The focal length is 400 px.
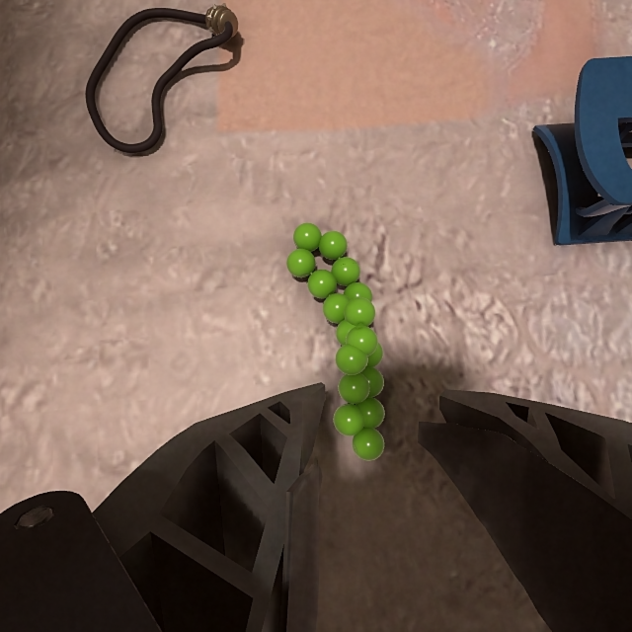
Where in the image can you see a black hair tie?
(225, 28)

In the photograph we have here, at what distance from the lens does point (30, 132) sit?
15.4 centimetres

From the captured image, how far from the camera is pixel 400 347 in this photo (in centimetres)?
13.9

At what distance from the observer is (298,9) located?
0.165 meters

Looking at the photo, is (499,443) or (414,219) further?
(414,219)

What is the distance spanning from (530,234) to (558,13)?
0.324 ft

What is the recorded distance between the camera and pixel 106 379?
136 mm

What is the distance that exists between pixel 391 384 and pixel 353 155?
87 millimetres

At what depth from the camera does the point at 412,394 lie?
0.443ft

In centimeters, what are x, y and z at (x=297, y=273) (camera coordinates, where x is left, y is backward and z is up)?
(0.6, -13.5, 1.4)

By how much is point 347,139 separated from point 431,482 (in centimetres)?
12.6

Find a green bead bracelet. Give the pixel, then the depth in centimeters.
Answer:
(358,354), 11.9 centimeters

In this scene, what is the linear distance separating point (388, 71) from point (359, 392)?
0.127m

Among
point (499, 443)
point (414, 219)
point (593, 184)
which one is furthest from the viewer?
point (414, 219)

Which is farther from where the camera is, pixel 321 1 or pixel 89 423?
pixel 321 1

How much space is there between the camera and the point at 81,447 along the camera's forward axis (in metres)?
0.131

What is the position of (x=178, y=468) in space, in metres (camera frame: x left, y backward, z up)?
(0.018, -0.052, -0.020)

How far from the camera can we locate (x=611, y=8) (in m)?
0.166

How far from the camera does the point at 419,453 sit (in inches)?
5.15
